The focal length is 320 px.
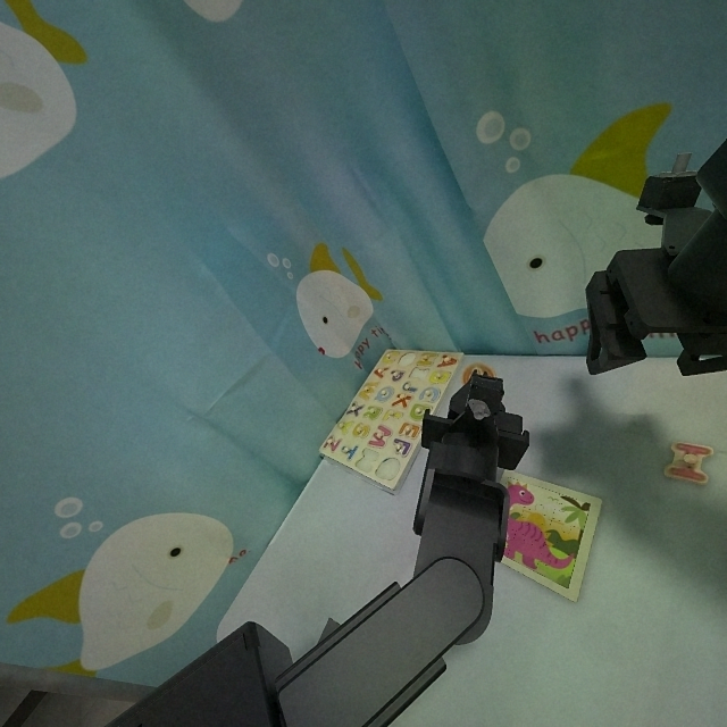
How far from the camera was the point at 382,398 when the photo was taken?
2.160ft

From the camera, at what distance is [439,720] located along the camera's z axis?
298 mm

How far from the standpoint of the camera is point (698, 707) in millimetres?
229

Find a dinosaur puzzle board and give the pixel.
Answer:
[583,552]

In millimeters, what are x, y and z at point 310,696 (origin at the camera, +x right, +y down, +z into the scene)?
(-33, 205, 196)

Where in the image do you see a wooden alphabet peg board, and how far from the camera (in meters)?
(392, 464), 0.531 meters

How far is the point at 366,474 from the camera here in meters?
0.544

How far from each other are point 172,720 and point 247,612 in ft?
1.134

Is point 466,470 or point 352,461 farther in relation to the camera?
point 352,461

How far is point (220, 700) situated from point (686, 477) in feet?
1.429

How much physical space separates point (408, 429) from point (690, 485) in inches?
13.32

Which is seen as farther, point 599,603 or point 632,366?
point 632,366

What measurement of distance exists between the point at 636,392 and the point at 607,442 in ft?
0.261

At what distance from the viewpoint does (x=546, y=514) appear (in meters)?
0.358

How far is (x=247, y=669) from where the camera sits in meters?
0.212

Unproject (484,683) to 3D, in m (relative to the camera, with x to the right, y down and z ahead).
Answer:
(0.113, 0.300, 0.298)

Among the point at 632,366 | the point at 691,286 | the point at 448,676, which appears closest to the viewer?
the point at 691,286

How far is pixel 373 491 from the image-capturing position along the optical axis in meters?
0.520

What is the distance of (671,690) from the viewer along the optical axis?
24.0 cm
